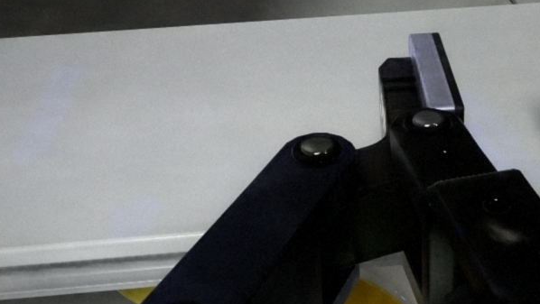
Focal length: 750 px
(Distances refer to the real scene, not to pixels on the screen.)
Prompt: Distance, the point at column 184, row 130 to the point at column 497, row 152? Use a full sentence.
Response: A straight line from the point at column 184, row 130 to the point at column 497, row 152 would be 9.0 cm long.

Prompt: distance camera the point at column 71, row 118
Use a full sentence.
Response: The range from the camera to the point at column 71, row 118 is 23.7 cm.

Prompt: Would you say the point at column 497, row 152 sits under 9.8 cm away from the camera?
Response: no

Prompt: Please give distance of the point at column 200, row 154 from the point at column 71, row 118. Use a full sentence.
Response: As the crow flies, the point at column 200, row 154 to the point at column 71, row 118 is 5.1 cm.

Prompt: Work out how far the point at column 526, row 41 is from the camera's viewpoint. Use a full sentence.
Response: The camera is separated from the point at column 526, row 41 by 25.8 cm.

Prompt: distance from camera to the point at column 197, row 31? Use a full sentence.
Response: From where the picture was taken, the point at column 197, row 31 is about 29.7 cm away.

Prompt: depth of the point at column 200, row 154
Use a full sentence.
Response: The z-distance from the camera to the point at column 200, row 154 is 20.9 cm.

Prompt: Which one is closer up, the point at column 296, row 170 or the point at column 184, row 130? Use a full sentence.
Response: Of the point at column 296, row 170 and the point at column 184, row 130, the lower depth value goes to the point at column 296, row 170.

